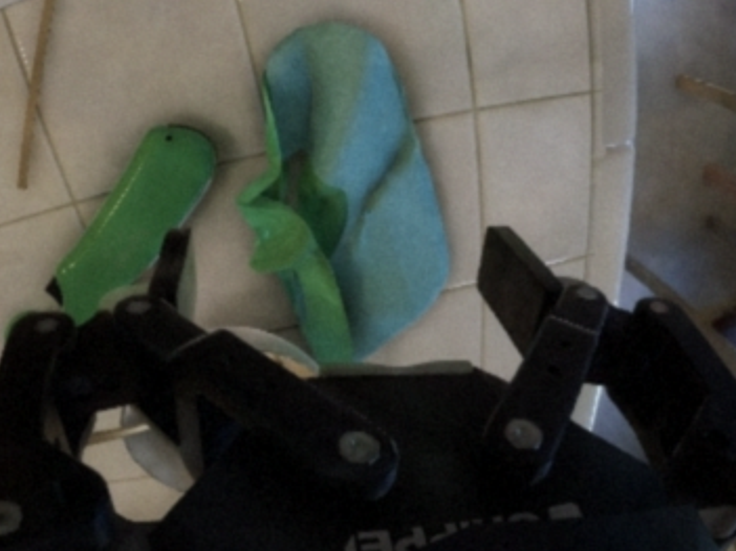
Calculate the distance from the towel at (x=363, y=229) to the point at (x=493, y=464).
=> About 22.6 cm apart.
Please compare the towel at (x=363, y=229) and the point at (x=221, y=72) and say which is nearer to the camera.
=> It looks like the point at (x=221, y=72) is nearer.
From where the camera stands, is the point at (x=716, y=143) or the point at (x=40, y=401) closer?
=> The point at (x=40, y=401) is closer.
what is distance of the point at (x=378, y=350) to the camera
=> The depth is 36.9 cm.
